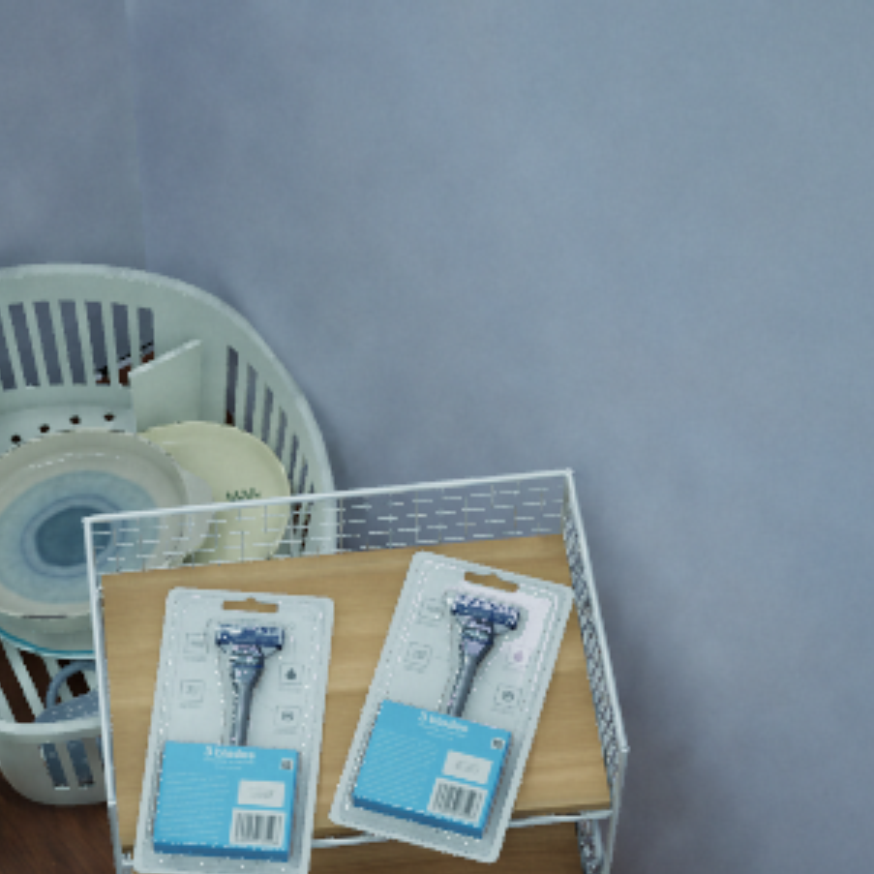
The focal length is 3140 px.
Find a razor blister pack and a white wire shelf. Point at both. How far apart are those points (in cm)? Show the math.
Razor blister pack: pixel (492, 689), depth ≈ 191.1 cm
White wire shelf: pixel (593, 683), depth ≈ 191.2 cm
Offset in the image plane ≈ 6.2 cm
Depth offset = 191.2 − 191.1 = 0.1 cm
Straight-line distance = √(offset in the image plane² + depth offset²) = √(6.2² + 0.1²) = 6.2 cm
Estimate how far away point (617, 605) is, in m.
1.99
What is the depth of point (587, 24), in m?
1.62
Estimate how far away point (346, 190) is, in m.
2.05
